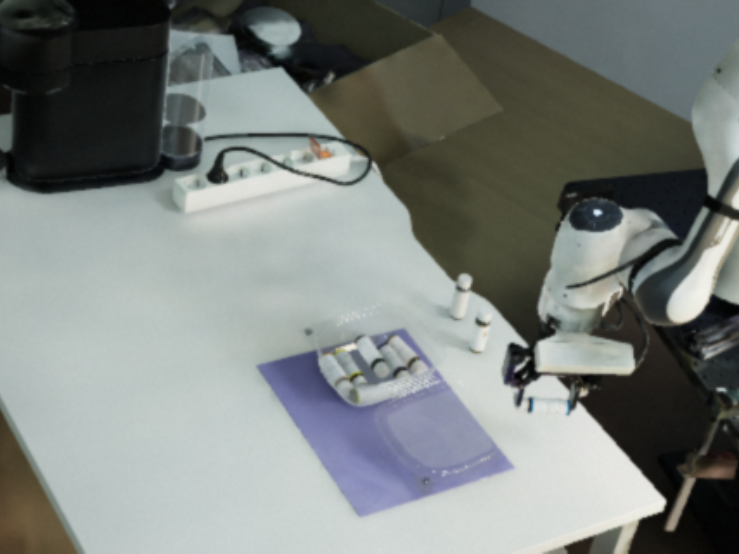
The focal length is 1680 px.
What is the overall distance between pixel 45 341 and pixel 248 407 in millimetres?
321

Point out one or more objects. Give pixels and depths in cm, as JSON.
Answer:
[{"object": "clear plastic container", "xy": [416, 412], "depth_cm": 241.5}, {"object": "black coffee machine", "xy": [71, 96], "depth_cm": 268.1}, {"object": "purple mat", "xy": [393, 485], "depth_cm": 235.2}, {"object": "white power strip", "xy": [196, 198], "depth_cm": 276.8}, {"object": "clear water tank", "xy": [187, 99], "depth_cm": 277.7}]

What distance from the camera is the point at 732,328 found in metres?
2.631

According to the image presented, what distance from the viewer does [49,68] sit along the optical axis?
2612mm

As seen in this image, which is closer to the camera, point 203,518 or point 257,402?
point 203,518

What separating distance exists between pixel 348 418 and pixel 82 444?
388mm

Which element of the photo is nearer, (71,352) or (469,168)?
(71,352)

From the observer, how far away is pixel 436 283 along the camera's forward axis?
2.731 metres

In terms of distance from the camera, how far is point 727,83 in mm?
2144

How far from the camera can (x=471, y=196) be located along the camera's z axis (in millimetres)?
4245

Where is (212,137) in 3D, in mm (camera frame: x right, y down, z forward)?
(-276, -244, 2943)

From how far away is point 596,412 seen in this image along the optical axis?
12.041 ft

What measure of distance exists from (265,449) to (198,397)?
138 millimetres

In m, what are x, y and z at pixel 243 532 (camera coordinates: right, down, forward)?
(-0.169, 0.342, 2.246)

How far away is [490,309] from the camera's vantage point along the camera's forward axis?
2698 mm

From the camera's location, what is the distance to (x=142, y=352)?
2496mm

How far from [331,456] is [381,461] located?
7.2 centimetres

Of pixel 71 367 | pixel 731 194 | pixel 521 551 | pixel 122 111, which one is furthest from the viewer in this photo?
pixel 122 111
